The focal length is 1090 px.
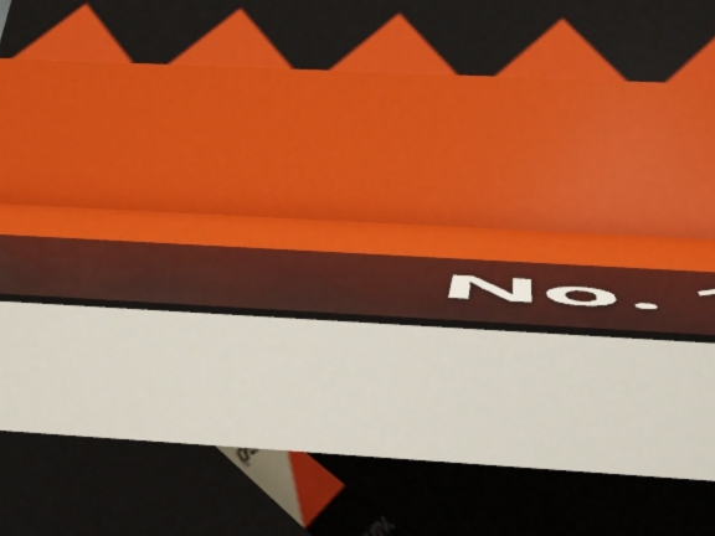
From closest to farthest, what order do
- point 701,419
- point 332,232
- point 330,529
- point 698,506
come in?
point 701,419
point 332,232
point 698,506
point 330,529

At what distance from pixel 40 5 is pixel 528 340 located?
0.313ft

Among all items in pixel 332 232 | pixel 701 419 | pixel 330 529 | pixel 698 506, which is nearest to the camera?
pixel 701 419

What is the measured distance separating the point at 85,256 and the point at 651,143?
0.235 ft

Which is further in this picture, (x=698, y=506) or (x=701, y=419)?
(x=698, y=506)

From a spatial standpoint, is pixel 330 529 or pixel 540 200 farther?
pixel 330 529

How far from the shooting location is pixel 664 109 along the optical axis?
0.140 metres

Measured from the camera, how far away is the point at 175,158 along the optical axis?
145 millimetres

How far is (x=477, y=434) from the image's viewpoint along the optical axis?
102mm

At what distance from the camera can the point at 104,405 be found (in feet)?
0.350

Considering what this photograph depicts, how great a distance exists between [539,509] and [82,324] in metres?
0.124

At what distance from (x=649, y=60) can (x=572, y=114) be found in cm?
1.3

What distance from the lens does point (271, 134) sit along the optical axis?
145mm

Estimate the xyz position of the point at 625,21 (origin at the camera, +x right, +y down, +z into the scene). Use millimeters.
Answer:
(36, -34, 147)

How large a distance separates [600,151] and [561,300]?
0.040 metres

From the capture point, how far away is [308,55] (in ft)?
0.490

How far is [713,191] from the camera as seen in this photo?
135 mm

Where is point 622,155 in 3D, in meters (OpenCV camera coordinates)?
(0.034, -0.014, 0.138)

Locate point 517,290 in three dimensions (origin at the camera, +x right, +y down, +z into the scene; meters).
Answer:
(0.016, 0.002, 0.108)

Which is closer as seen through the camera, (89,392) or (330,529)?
(89,392)

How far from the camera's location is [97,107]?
149 millimetres

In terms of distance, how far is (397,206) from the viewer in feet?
0.455
